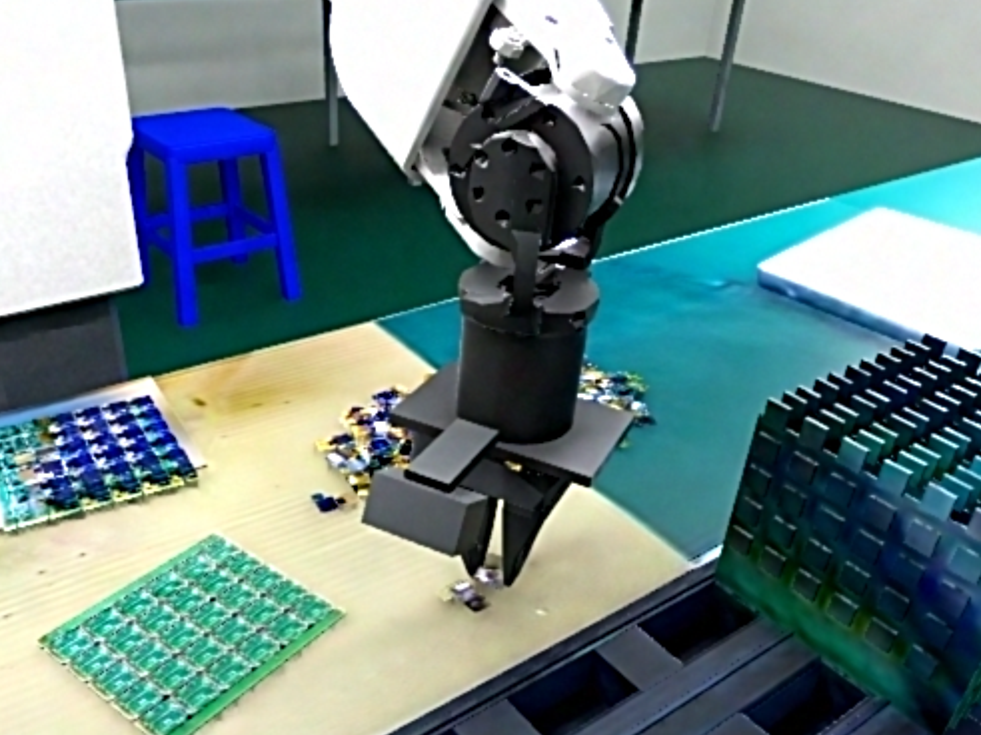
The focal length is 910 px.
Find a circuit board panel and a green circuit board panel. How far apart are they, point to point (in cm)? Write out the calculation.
Circuit board panel: at (128, 464), depth: about 56.9 cm
Green circuit board panel: at (236, 640), depth: about 45.6 cm
Gap in the image plane: about 12.9 cm
Depth gap = 56.9 - 45.6 = 11.3 cm
Distance = sqrt(gap in the image plane^2 + depth gap^2) = sqrt(12.9^2 + 11.3^2) = 17.1 cm
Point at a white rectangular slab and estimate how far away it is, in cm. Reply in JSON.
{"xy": [898, 264], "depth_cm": 93.8}
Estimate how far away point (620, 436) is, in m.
0.43
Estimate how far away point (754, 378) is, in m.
0.72
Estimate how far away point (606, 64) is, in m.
0.34
